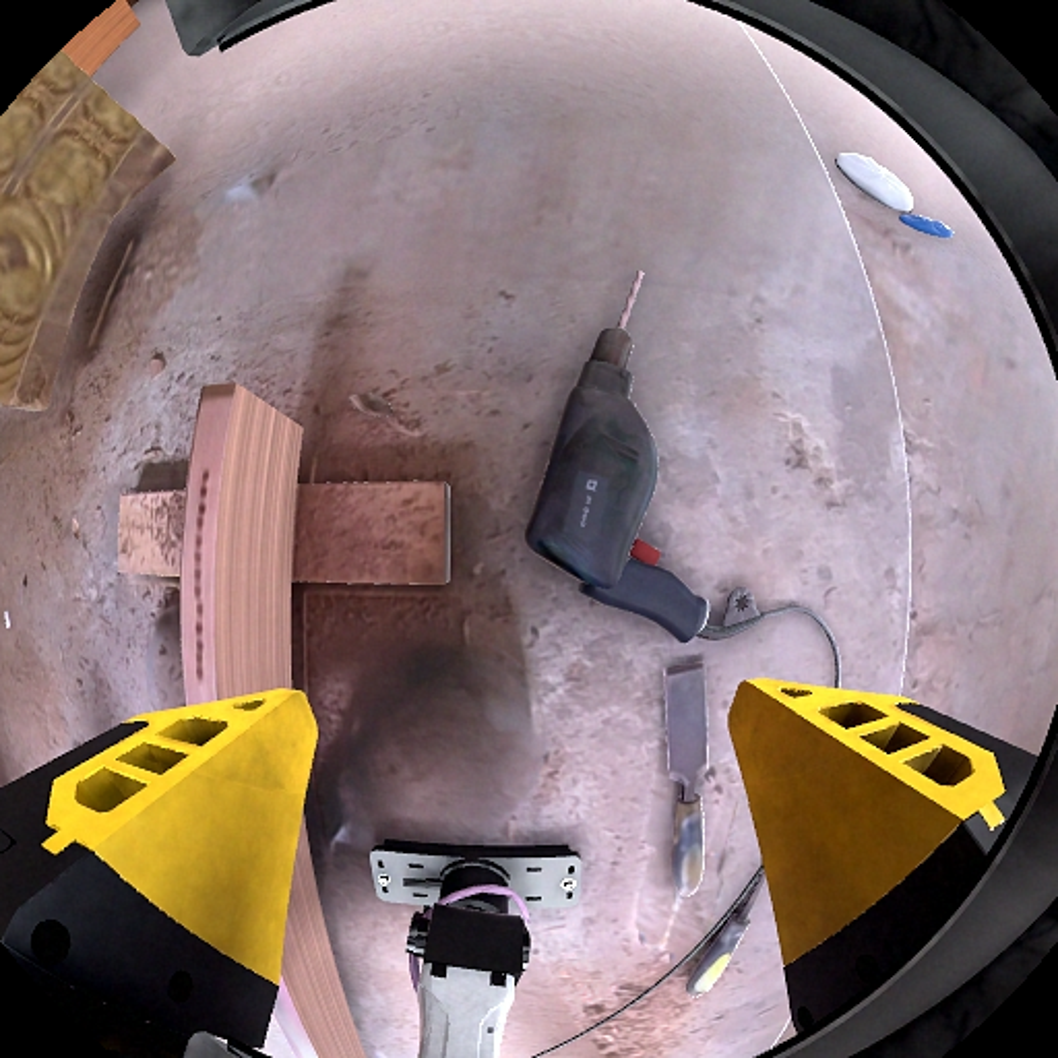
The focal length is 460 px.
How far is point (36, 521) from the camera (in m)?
0.364
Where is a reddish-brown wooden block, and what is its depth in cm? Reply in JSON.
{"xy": [368, 519], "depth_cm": 35.8}
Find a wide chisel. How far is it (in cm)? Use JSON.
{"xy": [685, 703], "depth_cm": 37.9}
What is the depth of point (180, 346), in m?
0.388
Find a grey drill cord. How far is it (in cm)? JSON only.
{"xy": [753, 618], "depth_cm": 38.4}
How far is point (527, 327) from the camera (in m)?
0.403
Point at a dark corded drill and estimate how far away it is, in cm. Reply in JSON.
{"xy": [618, 463], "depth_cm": 33.9}
